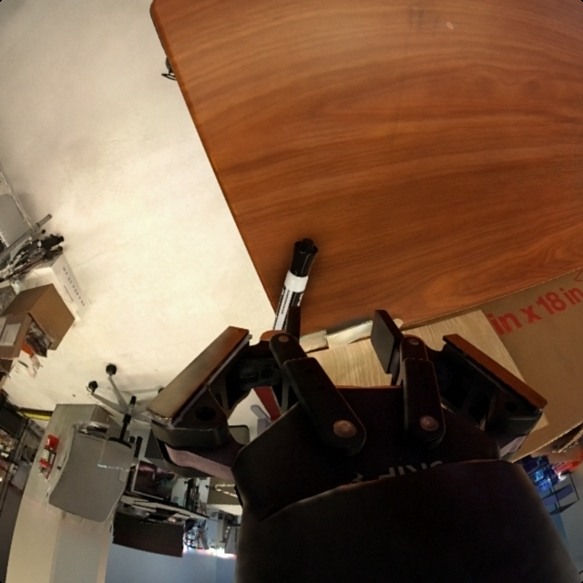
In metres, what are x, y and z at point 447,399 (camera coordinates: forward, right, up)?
(0.113, 0.074, -0.051)

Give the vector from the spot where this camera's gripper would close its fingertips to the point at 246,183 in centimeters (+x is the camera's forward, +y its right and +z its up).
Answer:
(1.7, -5.8, 9.3)

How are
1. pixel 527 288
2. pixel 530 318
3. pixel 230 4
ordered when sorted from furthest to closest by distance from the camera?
pixel 527 288
pixel 530 318
pixel 230 4

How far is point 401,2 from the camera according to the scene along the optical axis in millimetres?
104

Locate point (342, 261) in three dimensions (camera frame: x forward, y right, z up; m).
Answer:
(0.229, 0.042, 0.024)

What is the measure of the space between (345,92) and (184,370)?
0.592ft

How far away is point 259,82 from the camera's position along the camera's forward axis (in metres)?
0.144

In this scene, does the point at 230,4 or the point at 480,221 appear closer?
the point at 230,4

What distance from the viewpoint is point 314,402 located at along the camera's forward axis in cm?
7.8

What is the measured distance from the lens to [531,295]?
0.254 m

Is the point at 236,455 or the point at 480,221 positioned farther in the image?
the point at 480,221

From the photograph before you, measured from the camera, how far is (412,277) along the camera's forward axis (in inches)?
9.48

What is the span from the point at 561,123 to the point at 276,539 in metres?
0.332

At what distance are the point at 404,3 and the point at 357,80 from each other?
72 mm

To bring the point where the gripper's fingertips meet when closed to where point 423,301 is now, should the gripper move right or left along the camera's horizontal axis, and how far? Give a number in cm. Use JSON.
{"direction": "right", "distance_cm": 10.3}

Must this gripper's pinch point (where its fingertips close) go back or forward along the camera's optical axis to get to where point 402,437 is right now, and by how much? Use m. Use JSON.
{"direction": "back", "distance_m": 0.098}

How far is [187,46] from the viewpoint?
4.86 inches

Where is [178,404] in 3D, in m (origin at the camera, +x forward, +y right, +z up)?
(0.072, -0.032, -0.032)

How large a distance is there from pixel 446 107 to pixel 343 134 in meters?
0.081

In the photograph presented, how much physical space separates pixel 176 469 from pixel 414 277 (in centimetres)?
23.5

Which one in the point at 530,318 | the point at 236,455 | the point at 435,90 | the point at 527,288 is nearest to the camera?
the point at 236,455

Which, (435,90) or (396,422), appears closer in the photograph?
(396,422)

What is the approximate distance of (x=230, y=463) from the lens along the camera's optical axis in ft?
0.226

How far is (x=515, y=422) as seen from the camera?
0.069m

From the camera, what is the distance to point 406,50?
0.127m

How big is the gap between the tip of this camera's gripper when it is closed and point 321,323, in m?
0.103

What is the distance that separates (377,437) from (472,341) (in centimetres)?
23.6
